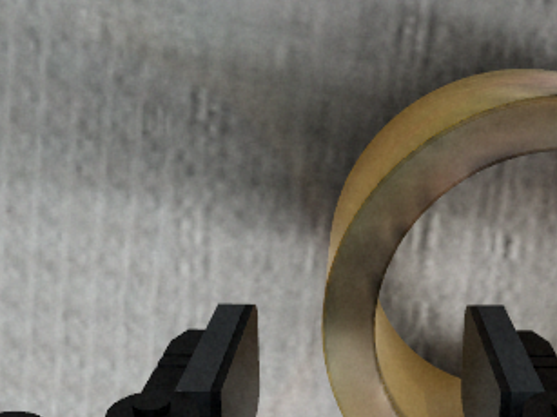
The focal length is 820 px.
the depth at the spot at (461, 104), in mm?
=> The estimated depth of the spot at (461, 104) from the camera is 167mm.
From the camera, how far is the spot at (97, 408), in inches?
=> Seen from the camera, the spot at (97, 408) lies at a depth of 9.0in.
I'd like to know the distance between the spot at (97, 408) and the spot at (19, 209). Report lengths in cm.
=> In the real scene, the spot at (97, 408) and the spot at (19, 209) are separated by 5.8cm, point to point.
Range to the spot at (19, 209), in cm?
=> Looking through the camera, the spot at (19, 209) is about 21.6cm away.
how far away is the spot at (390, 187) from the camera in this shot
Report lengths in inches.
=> The range from the camera to the spot at (390, 187) is 6.2in.
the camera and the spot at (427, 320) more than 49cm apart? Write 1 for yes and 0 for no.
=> 0
